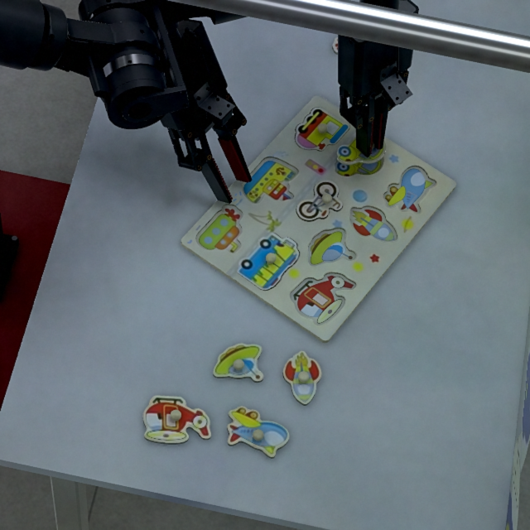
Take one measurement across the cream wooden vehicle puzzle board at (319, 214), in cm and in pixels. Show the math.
Physical span ≈ 23.0 cm
Edges: (254, 160), (387, 270)
Apparent span = √((387 − 254)² + (270 − 160)²) = 173 px
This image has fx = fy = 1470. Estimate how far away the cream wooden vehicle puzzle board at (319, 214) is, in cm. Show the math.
Distance = focal length × physical span / apparent span = 1470 × 23.0 / 173 = 195.4 cm
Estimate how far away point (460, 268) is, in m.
1.871
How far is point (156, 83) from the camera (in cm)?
147.3
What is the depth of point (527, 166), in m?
1.960
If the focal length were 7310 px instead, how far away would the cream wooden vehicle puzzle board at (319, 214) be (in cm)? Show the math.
Distance = focal length × physical span / apparent span = 7310 × 23.0 / 173 = 971.8 cm
